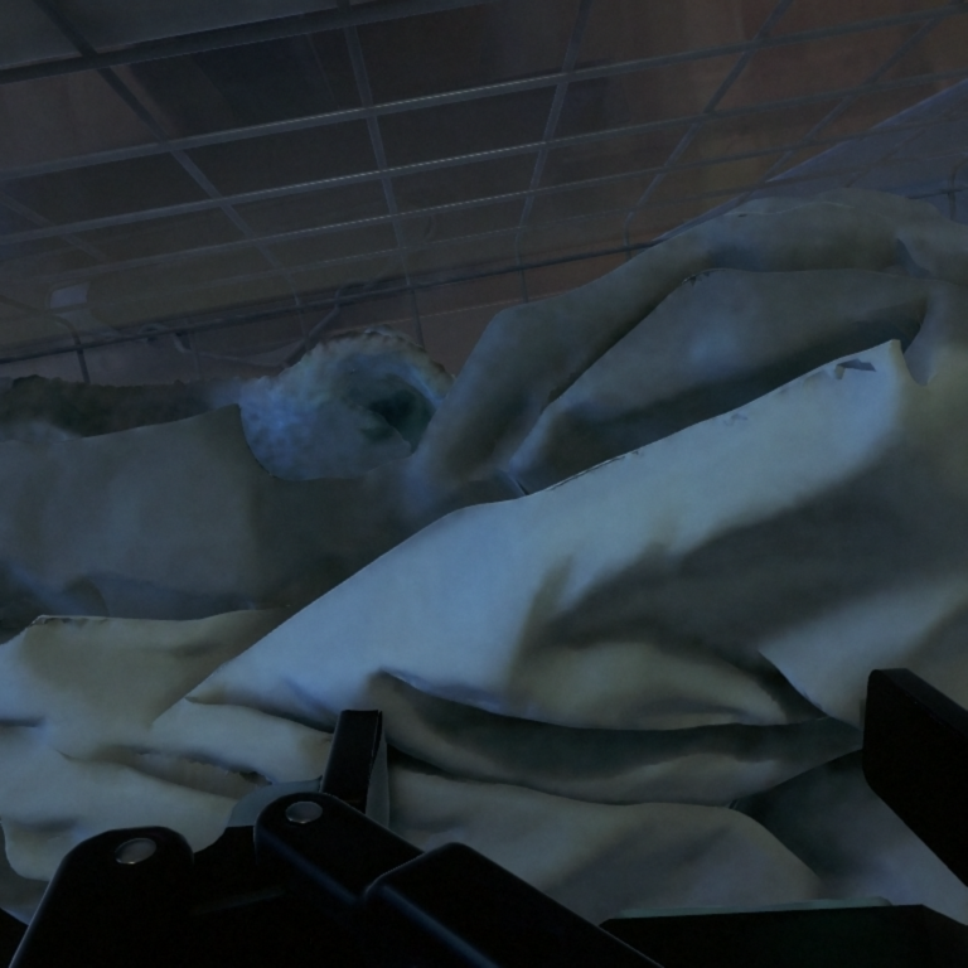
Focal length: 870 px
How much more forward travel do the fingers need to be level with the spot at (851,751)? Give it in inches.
0.6 in
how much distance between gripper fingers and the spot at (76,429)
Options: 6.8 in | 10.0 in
6.8 in
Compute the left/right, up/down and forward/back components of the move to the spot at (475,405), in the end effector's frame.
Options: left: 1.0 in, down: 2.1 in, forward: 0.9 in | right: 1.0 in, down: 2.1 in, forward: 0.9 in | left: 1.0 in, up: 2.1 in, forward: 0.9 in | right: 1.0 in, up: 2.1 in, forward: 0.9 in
left: 1.0 in, up: 2.1 in, forward: 0.9 in
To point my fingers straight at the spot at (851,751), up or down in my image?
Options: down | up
down
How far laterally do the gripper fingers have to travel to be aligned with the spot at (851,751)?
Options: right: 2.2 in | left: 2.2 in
right: 2.2 in
